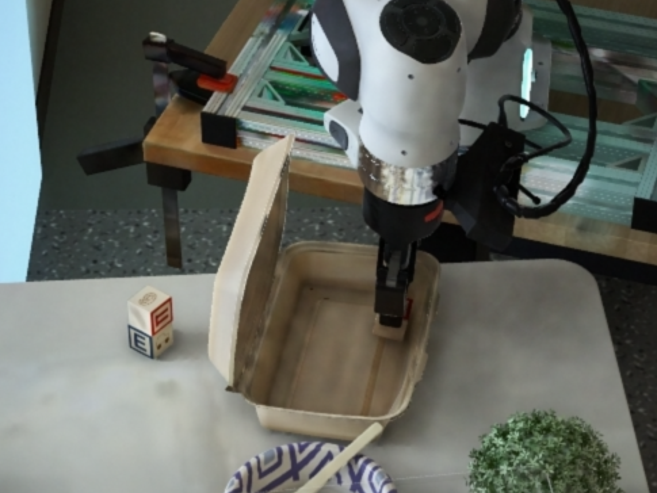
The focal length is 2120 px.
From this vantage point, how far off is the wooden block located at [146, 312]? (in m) 1.97 m
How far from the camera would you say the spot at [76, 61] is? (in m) 3.66 m
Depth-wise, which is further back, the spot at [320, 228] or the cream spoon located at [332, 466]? the spot at [320, 228]
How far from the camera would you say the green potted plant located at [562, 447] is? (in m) 1.76 m
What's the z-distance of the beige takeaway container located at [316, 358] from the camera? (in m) 1.99 m
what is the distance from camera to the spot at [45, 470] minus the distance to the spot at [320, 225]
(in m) -1.43 m
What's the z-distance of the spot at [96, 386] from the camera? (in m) 1.98 m
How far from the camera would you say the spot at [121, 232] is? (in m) 3.31 m
